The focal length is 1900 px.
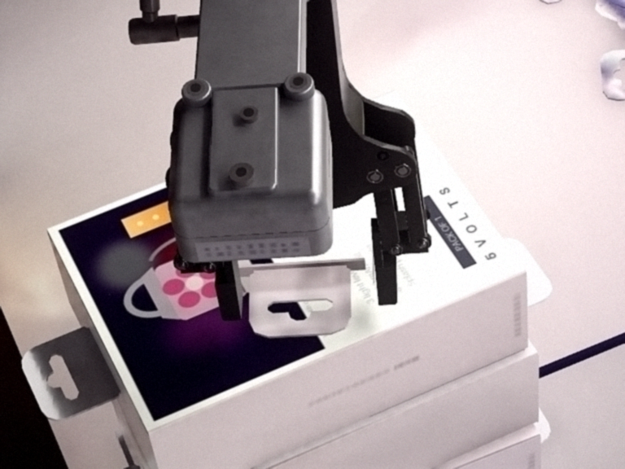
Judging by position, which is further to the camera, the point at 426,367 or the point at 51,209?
the point at 51,209

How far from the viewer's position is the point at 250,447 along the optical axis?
0.748 meters

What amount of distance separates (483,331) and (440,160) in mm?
77

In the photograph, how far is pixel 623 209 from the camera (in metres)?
1.024

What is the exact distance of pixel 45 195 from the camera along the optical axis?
1072mm

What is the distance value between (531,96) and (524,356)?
1.094 feet

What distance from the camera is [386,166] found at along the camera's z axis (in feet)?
2.207

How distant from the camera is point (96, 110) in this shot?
1.113 meters

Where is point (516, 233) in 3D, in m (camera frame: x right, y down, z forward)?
(0.110, -0.001, 1.021)

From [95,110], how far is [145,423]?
0.426 metres

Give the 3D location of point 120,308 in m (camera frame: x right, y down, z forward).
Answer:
(-0.076, 0.029, 0.755)

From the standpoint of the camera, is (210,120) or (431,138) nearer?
(210,120)

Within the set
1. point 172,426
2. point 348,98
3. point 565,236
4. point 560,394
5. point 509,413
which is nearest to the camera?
point 348,98

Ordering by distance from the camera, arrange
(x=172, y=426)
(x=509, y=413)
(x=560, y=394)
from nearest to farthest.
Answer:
(x=172, y=426) < (x=509, y=413) < (x=560, y=394)

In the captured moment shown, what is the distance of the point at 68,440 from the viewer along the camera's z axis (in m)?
0.959

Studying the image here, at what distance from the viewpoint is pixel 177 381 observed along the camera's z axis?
728 mm

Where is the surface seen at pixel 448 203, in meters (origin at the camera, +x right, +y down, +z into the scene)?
(0.056, -0.013, 0.775)

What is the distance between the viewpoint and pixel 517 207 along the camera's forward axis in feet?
3.388

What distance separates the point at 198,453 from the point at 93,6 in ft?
1.639

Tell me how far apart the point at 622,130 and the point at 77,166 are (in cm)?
30.9

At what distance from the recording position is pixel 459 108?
3.562 feet

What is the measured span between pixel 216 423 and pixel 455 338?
103 mm

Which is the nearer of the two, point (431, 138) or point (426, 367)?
point (426, 367)
